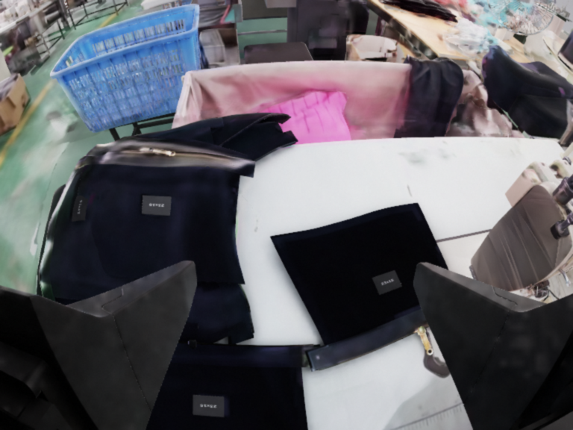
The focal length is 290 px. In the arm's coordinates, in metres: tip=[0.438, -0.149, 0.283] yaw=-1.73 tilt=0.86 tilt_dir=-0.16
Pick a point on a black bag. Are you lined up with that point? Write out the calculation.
Black bag: at (346, 304)
Going straight down, the gripper lands at: (290, 350)
Offset right in the image ≈ 0.069 m
Offset up in the image ≈ 0.056 m
Image right, in the arm's axes = (cos(yaw), sin(yaw)) = (cos(-1.73), sin(-1.73)) = (-0.159, -0.987)
Image up, in the arm's axes = (-sin(yaw), cos(yaw)) = (0.987, -0.159)
Move = offset right × image right + offset up × image up = 0.069 × (-0.159, -0.987) + 0.056 × (0.987, -0.159) = (0.044, -0.077) m
Target = tip + move = (0.438, -0.149) + (0.044, -0.077) = (0.482, -0.226) m
Length of the move = √(0.044² + (-0.077)²) = 0.089 m
Lined up (within 0.02 m)? 0.089 ≥ 0.02, so no
